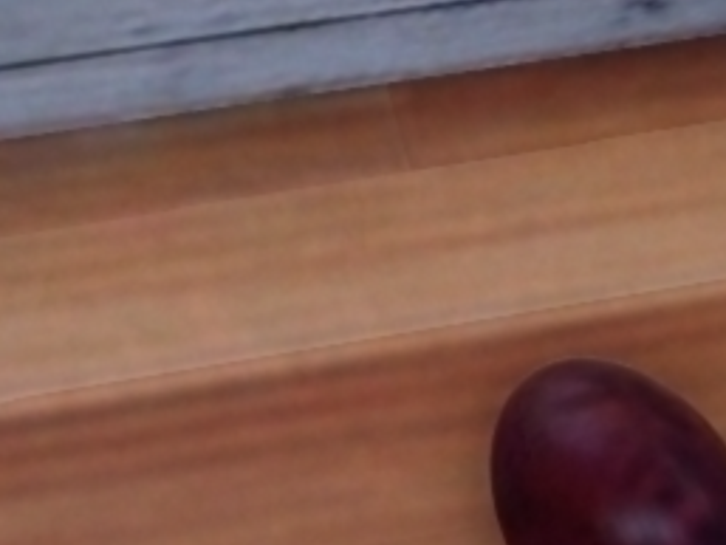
- I want to know how far the spot at pixel (103, 495) is from the camera. [inches]
- 9.0 inches
- What's the additional depth of the spot at pixel (707, 88) compared with the spot at pixel (88, 464), in inches?
- 1.6 inches
- What's the spatial distance between the spot at pixel (218, 467) and the spot at pixel (88, 464), in inches?
- 0.7 inches
- Give me the depth of the spot at pixel (484, 419). [inches]
- 9.3 inches
- What's the 3D distance the spot at pixel (484, 419) to the spot at pixel (588, 105), in inches?
- 2.3 inches
- Looking at this photo, is the spot at pixel (218, 467) farther from the camera than the spot at pixel (588, 105)? Answer yes or no.
- no
